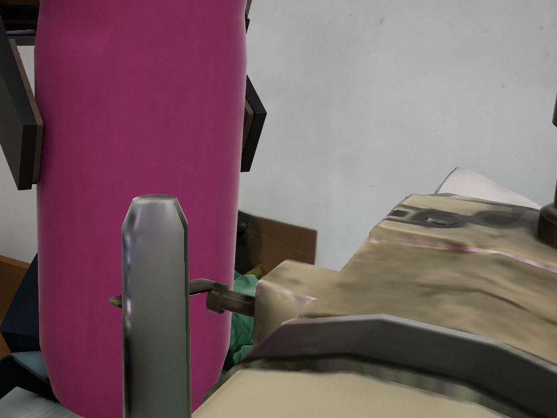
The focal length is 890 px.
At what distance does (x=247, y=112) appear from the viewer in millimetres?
293

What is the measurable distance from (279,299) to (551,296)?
0.049 meters

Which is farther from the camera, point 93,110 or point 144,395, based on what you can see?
point 93,110

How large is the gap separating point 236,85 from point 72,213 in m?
0.062

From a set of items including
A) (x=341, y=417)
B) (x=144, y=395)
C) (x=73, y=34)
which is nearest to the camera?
(x=144, y=395)

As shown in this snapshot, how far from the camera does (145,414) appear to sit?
2.63 inches

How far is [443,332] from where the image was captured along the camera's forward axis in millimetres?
140

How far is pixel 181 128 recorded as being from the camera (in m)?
0.258

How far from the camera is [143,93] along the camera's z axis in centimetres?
25.1

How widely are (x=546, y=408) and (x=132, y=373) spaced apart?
0.076 meters

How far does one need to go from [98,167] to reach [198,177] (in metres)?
0.029

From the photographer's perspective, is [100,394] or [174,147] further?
[100,394]

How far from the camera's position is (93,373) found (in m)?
0.282

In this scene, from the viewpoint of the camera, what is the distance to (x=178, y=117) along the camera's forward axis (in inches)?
10.10

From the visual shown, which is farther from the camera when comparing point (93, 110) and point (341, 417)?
point (93, 110)

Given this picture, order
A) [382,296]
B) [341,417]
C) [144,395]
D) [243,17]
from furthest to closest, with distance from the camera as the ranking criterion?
[243,17]
[382,296]
[341,417]
[144,395]

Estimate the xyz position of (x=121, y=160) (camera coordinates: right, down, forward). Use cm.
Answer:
(-4.5, -1.4, 25.7)

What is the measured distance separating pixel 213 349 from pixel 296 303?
0.139 metres

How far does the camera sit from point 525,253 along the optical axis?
0.173 meters

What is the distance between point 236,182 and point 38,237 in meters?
0.066

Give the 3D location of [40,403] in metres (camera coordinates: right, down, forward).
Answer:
(-0.247, 0.202, 0.925)

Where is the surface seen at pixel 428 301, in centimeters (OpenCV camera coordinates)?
(2.6, 1.6, 15.5)

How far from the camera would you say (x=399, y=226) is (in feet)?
0.608
